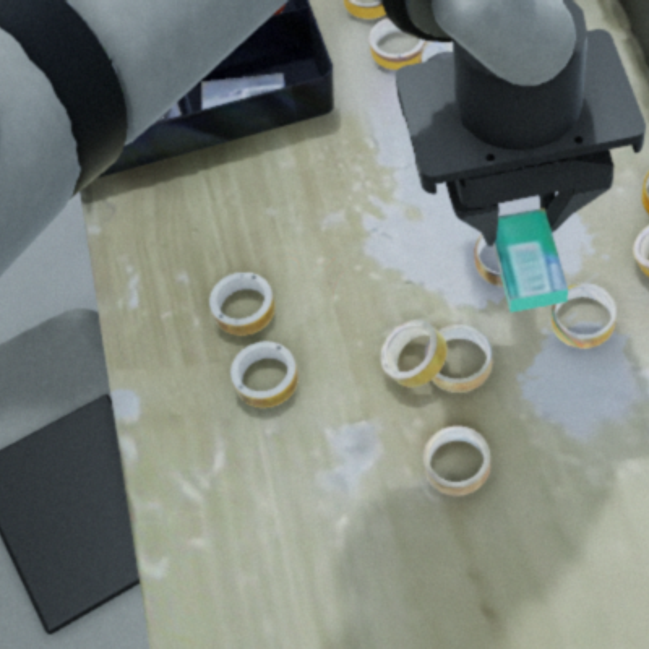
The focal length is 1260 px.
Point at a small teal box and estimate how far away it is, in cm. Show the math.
Position in the image: (539, 283)
Edge pixels: (498, 267), (558, 252)
Apparent span = sqrt((558 - 498)**2 + (267 - 252)**2) = 62 px
Real span ~ 3.1 cm
Depth = focal length * real span / apparent span = 1260 * 3.1 / 62 = 63.0 cm
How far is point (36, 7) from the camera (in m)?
0.30
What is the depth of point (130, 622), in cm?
115.7
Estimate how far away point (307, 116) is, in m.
0.78
